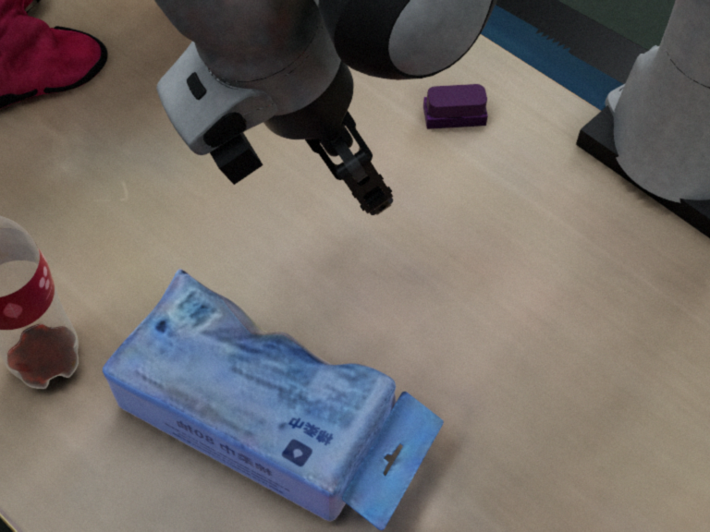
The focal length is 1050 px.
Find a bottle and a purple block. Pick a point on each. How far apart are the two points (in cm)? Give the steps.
Bottle: at (25, 326), depth ≈ 81.5 cm
Purple block: at (446, 112), depth ≈ 106.7 cm
Offset in the image plane ≈ 39.8 cm
Depth offset = 106.7 - 81.5 = 25.2 cm
Distance = sqrt(offset in the image plane^2 + depth offset^2) = sqrt(39.8^2 + 25.2^2) = 47.1 cm
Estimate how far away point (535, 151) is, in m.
1.073
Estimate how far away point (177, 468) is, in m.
0.873
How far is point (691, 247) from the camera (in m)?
1.015
